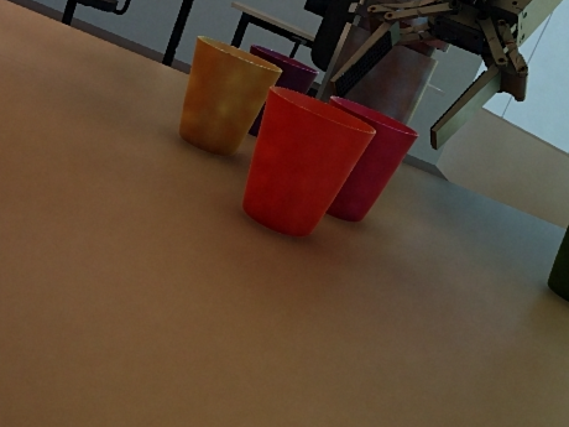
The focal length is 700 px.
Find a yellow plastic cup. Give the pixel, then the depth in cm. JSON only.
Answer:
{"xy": [215, 97], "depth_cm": 58.0}

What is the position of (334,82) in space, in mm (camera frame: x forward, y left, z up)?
(590, -42, 109)

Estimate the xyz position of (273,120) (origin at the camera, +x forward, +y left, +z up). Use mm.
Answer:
(453, 7, 60)

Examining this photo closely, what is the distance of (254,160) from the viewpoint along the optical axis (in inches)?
18.63

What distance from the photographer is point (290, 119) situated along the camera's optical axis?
44.4 cm

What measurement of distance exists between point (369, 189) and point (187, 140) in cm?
16.2

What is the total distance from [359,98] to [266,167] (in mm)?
624

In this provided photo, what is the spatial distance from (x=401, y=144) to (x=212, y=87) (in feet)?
0.527

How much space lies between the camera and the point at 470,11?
604 mm

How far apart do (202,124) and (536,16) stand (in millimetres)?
298

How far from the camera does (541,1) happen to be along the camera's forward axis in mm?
599

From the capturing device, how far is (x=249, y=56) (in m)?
0.639

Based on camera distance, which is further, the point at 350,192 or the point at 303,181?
the point at 350,192

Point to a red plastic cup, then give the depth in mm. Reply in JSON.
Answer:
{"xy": [295, 156], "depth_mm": 449}

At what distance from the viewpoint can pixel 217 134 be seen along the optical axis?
0.594m

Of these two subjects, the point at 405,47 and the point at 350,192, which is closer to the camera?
the point at 350,192

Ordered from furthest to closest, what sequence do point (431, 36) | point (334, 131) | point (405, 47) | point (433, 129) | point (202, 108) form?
point (405, 47) → point (431, 36) → point (202, 108) → point (433, 129) → point (334, 131)

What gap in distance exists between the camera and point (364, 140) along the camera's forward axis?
0.456 metres

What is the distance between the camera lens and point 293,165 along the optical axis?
0.451 meters
